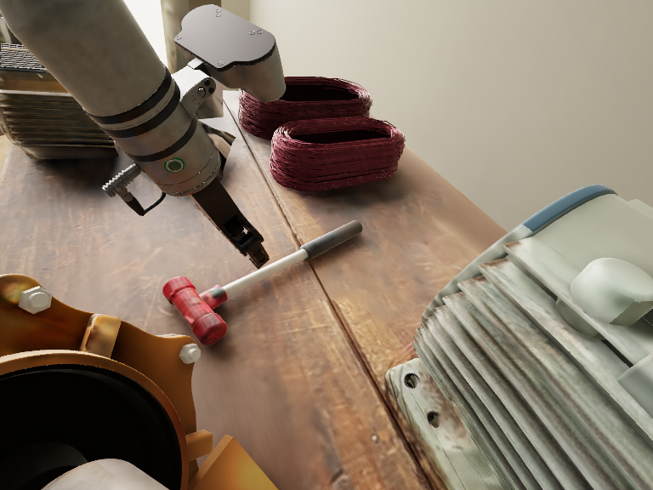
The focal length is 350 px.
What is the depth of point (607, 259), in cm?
22.9
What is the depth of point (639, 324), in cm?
22.3
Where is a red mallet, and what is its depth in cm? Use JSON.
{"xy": [208, 325], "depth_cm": 35.5}
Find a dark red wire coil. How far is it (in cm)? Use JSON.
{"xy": [339, 150], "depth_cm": 60.7}
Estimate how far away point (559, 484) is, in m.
0.220
